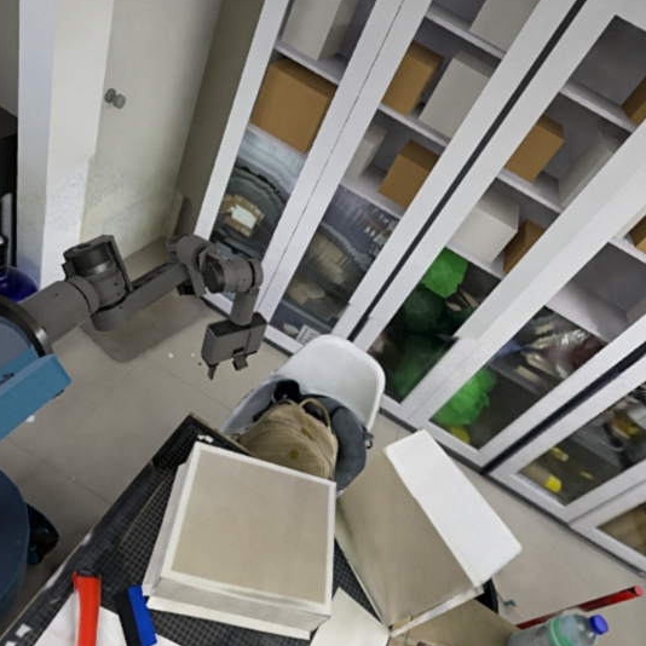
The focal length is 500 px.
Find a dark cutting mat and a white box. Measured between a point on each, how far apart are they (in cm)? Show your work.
Dark cutting mat: at (101, 549), depth ~ 89.8 cm
White box: at (255, 563), depth ~ 88.0 cm
Offset in the image plane ~ 28.2 cm
Depth offset = 89.8 - 88.0 = 1.8 cm
Distance = sqrt(offset in the image plane**2 + depth offset**2) = sqrt(28.2**2 + 1.8**2) = 28.3 cm
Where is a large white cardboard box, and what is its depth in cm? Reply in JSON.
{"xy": [430, 537], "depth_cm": 85.5}
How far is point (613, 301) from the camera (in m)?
2.124
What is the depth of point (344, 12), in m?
1.793
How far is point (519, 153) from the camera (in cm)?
174.4
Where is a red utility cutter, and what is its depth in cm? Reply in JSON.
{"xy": [91, 584], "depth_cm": 84.0}
